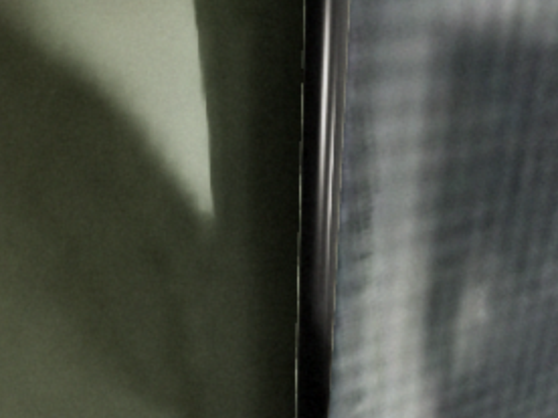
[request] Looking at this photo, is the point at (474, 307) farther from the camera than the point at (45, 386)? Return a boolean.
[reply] true
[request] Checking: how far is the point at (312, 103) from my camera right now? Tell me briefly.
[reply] Roughly 7.4 centimetres from the viewpoint.
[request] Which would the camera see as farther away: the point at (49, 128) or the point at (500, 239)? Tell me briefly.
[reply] The point at (500, 239) is the more distant one.
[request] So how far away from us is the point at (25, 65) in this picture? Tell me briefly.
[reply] Around 9.4 centimetres.
